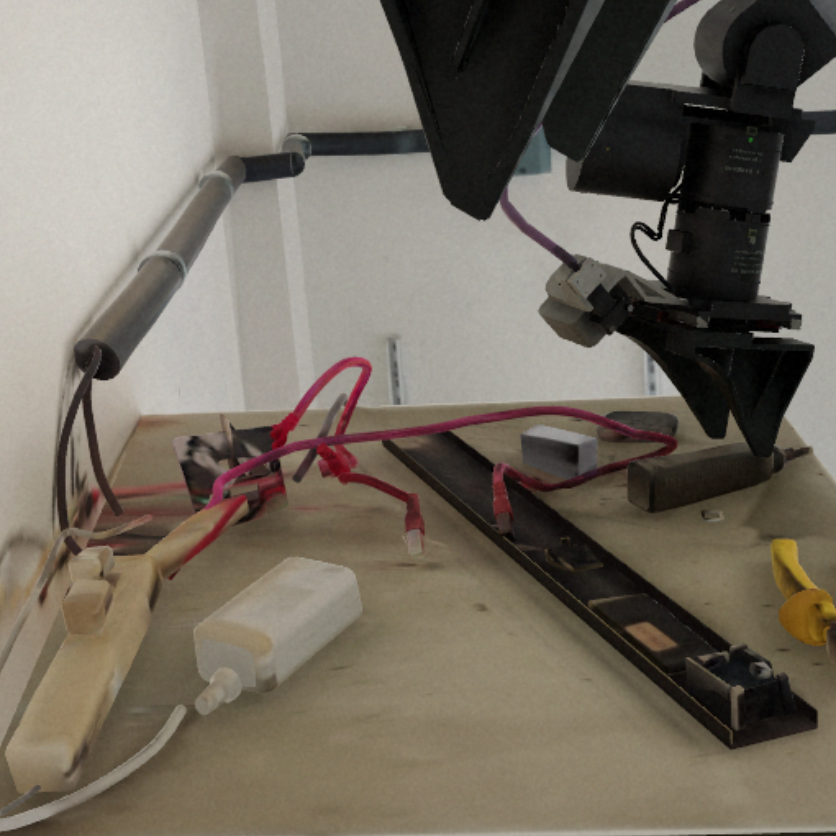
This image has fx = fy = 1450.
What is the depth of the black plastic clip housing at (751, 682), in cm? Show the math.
Actual size ≈ 4.3 cm
Edge pixels: (698, 697), (786, 674)
Size in the image = √((786 - 698)² + (697 - 674)²) = 91 px
Depth = focal length × actual size / size in the image = 1450 × 4.3 / 91 = 68.5 cm
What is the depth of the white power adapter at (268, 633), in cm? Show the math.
Actual size ≈ 5.1 cm
Edge pixels: (238, 593), (296, 669)
Size in the image = √((296 - 238)² + (669 - 593)²) = 96 px
Depth = focal length × actual size / size in the image = 1450 × 5.1 / 96 = 77.0 cm
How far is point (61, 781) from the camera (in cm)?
62.2
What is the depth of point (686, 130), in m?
0.89
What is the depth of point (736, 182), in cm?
88.1
